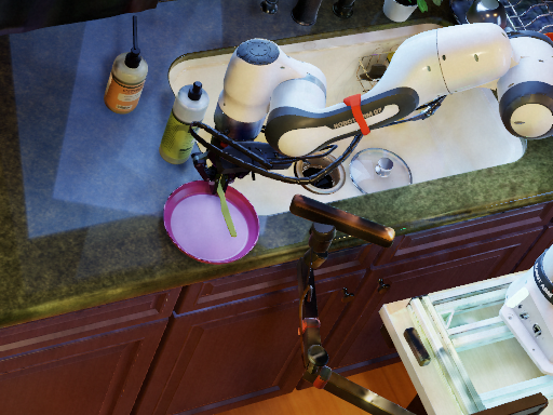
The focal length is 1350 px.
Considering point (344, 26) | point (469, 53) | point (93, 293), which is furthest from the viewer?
point (344, 26)

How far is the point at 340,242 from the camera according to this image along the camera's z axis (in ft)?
8.54

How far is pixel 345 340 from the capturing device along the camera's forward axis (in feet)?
10.27

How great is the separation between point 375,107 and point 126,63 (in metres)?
0.56

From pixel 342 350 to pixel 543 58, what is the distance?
117.5 cm

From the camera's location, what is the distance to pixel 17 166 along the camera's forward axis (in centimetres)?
249.2

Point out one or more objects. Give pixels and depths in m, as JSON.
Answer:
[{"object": "water faucet", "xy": [304, 16], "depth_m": 2.877}, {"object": "side sprayer", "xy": [339, 11], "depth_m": 2.932}, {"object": "yellow-green knife", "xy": [228, 215], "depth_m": 2.471}, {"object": "green soap bottle", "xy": [180, 148], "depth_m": 2.547}, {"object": "orange soap bottle", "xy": [124, 91], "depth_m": 2.559}]

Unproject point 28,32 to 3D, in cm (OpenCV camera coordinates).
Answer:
(-49.3, -34.7, 267.9)

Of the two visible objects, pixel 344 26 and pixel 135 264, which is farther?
pixel 344 26

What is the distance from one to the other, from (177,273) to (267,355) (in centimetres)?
61.7

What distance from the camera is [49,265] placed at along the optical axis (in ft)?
7.85

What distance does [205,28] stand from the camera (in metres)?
2.81

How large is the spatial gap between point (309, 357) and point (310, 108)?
41.1 centimetres

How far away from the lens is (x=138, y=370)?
2791 millimetres

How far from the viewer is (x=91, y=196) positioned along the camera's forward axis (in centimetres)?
250.0

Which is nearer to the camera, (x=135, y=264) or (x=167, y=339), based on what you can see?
(x=135, y=264)

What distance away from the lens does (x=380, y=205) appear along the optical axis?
2673 millimetres

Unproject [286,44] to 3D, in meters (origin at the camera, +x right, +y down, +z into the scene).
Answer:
(0.022, -0.347, 2.877)
